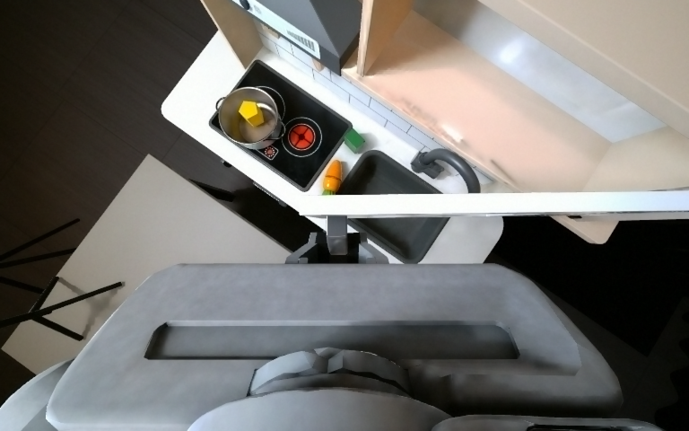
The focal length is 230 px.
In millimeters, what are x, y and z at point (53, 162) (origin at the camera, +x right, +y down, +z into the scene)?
(-1364, -246, 1060)

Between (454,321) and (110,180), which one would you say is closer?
(454,321)

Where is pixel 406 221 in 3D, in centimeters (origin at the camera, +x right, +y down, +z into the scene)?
(15.7, 1.5, 57.0)

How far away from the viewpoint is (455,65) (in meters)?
0.254

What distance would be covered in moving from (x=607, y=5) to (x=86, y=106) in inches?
67.55

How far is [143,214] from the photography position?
0.618 meters

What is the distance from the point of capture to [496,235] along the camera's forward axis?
1.671 feet

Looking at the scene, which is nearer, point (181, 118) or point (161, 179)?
point (181, 118)

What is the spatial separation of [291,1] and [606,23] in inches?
9.54

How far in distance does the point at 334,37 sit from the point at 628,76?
221mm

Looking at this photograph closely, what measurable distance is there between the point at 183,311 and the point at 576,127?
38.8 cm

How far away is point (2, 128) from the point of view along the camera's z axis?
1.066m

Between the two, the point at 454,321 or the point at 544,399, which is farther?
the point at 454,321

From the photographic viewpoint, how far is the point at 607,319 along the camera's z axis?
1.045m

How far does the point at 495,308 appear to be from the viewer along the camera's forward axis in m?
0.101

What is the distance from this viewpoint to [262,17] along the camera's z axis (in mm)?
253

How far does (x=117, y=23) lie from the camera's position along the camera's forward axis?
1099mm

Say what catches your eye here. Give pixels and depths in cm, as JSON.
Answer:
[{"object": "faucet", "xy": [465, 168], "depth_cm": 37.3}, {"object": "yellow block", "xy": [255, 120], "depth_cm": 48.9}, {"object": "microwave door", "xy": [390, 204], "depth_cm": 12.4}, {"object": "green block", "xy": [351, 140], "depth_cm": 47.8}]
